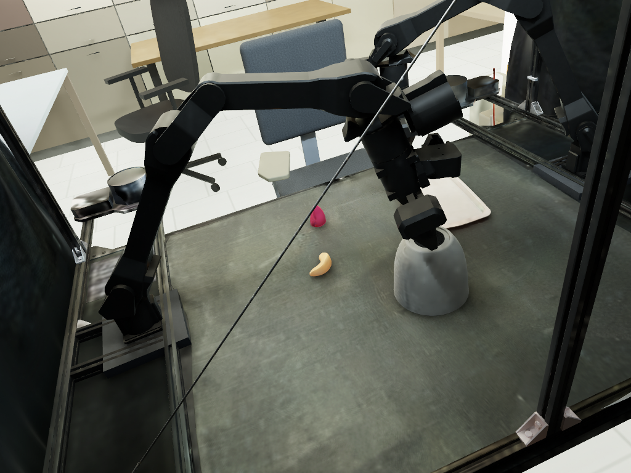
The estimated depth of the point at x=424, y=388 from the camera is 63 centimetres.
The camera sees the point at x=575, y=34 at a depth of 109 centimetres.
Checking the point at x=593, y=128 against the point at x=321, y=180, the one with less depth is the point at x=593, y=128.
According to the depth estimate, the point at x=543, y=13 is 78 centimetres from the camera.
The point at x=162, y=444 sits 63 centimetres from the camera.
